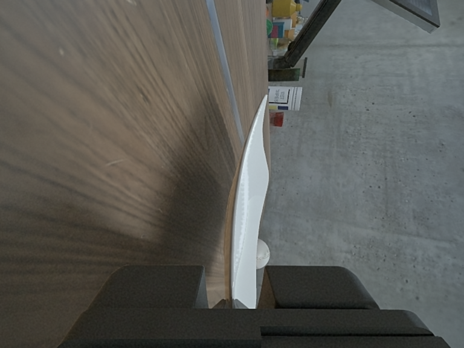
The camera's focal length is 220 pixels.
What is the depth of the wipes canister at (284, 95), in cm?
101.0
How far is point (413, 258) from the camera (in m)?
0.847
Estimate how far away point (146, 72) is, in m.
0.139
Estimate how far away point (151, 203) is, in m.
0.165
